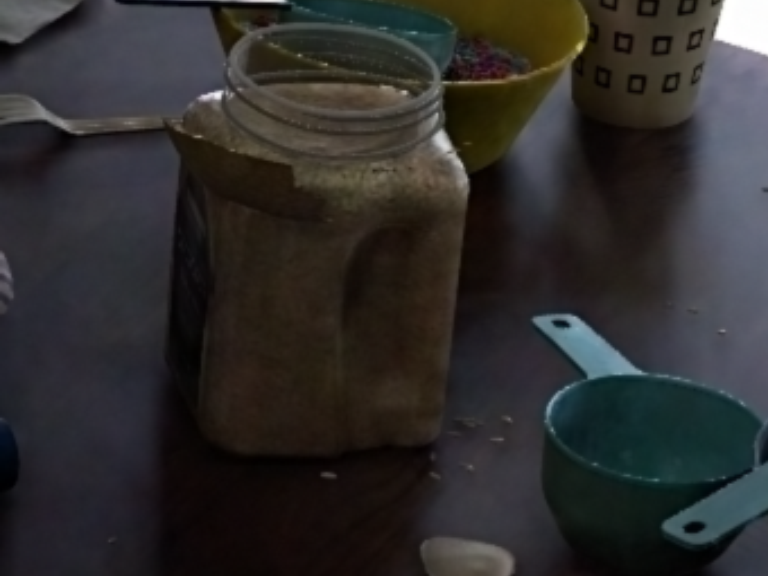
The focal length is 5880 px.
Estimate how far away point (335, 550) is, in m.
2.305
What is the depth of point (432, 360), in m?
2.368
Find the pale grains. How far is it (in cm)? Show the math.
Pixel: (260, 184)
Endpoints: (167, 131), (327, 221)
Apparent size = √((327 - 167)² + (221 - 131)²) = 184 px
Physical size ≈ 7.3 cm
Distance = focal length · physical size / apparent size = 5880 · 7.3 / 184 = 233.3 cm
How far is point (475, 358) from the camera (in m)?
2.472
